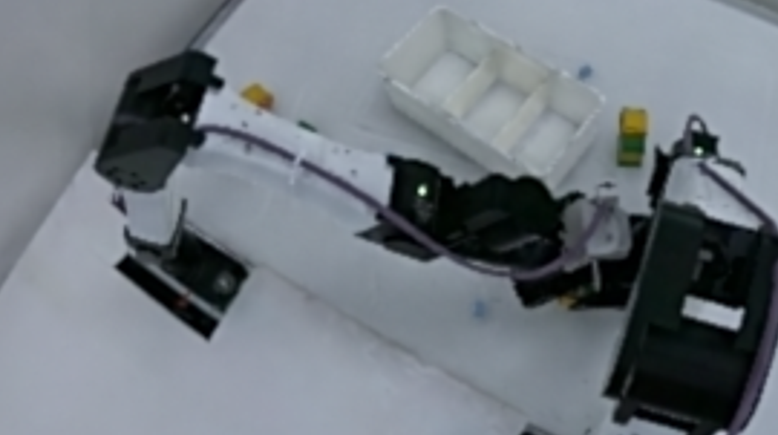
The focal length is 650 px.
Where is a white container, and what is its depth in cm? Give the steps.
Position in the image: (442, 79)
Endpoints: (398, 44), (581, 152)
Apparent span = √((581 − 398)² + (152 − 44)²) = 212 px
Actual span ≈ 29.4 cm
Distance = focal length × actual span ÷ apparent span = 650 × 29.4 ÷ 212 = 90.1 cm
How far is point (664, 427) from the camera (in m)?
0.372
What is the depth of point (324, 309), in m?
0.818
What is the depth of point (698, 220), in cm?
35.5
